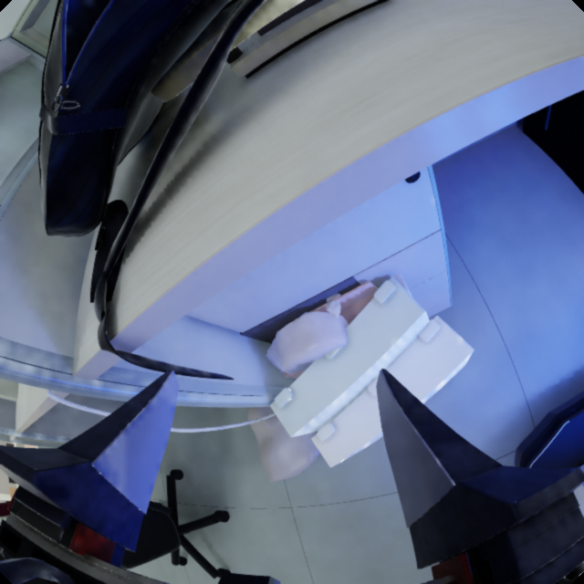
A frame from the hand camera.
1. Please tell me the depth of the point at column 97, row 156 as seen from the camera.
14.2 centimetres
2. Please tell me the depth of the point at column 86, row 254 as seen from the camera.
29.3 centimetres
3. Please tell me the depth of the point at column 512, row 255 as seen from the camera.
64.5 centimetres
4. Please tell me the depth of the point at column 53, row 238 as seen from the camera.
25.3 centimetres
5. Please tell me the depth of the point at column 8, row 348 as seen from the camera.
16.1 centimetres
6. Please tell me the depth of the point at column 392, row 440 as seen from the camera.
8.4 centimetres
